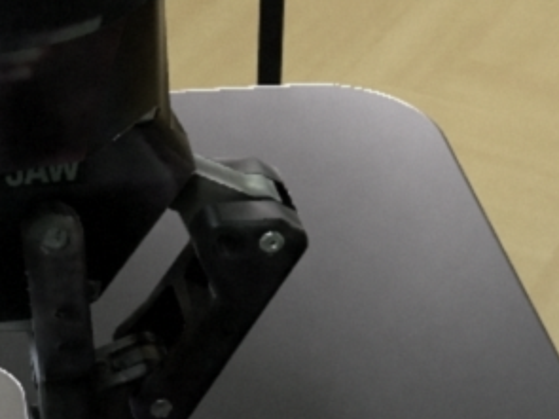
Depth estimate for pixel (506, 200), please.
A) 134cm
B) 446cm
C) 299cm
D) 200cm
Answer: D
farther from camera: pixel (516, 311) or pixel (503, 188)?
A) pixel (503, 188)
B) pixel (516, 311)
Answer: A
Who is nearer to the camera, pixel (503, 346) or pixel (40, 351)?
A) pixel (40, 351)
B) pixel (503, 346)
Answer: A
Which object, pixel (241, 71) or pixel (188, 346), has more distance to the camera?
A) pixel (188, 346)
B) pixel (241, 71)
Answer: B
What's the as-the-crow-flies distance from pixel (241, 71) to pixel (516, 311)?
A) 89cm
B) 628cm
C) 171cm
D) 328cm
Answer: C
